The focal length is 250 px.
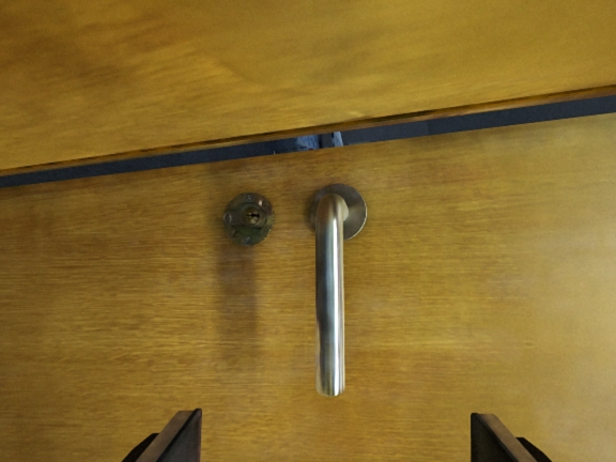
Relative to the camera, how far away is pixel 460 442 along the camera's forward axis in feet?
0.57

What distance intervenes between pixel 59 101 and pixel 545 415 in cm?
34.2

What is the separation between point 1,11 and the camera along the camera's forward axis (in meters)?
0.08

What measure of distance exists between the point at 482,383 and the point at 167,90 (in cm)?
26.7

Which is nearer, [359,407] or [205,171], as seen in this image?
[359,407]

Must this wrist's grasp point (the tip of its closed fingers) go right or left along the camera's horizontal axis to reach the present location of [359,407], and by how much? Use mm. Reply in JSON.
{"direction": "right", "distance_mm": 33}

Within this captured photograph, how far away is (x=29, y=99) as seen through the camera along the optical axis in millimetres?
119

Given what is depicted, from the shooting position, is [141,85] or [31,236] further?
[31,236]

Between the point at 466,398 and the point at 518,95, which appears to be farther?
the point at 466,398

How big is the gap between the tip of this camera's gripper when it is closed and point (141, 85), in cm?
15.1

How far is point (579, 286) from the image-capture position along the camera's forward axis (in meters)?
0.16

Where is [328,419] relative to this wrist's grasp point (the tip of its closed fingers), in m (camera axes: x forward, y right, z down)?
(0.109, 0.008, 0.087)

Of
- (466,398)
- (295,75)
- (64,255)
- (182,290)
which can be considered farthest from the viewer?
(64,255)

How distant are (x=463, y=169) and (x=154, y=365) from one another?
1.057 feet

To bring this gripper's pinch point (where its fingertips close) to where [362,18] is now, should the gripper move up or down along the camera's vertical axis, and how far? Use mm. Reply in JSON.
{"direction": "up", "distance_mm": 134}

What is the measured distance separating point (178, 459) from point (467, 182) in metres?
0.23

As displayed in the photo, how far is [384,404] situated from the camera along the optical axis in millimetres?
189

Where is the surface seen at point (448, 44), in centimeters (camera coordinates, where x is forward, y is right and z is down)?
(8.8, 5.3, -7.0)

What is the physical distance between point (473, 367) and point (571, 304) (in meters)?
0.08

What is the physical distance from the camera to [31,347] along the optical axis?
0.28 meters

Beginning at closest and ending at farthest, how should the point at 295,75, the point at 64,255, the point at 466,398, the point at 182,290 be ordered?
the point at 295,75, the point at 466,398, the point at 182,290, the point at 64,255

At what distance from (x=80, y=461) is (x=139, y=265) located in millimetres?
191

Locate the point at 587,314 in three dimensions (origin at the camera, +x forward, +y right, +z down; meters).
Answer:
(0.160, 0.202, 0.060)

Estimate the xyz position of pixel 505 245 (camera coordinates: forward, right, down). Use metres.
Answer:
(0.177, 0.153, 0.011)

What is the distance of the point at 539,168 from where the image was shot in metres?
0.17

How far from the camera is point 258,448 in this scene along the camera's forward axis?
0.21 metres

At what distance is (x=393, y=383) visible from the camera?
7.43 inches
